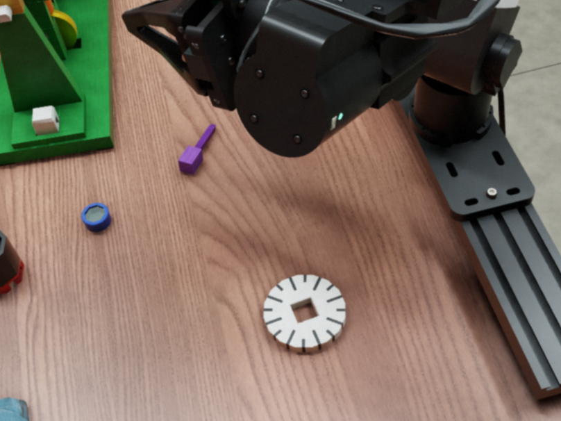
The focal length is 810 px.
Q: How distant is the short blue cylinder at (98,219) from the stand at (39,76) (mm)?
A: 146 mm
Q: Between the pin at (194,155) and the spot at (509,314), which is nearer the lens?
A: The spot at (509,314)
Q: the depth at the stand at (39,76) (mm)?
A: 727 mm
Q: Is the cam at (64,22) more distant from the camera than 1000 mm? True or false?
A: False
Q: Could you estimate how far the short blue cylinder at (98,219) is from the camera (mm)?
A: 699 mm
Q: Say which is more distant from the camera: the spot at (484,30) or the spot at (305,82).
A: The spot at (484,30)
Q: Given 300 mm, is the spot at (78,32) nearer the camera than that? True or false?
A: False
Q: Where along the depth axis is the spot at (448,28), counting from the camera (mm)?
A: 364 mm
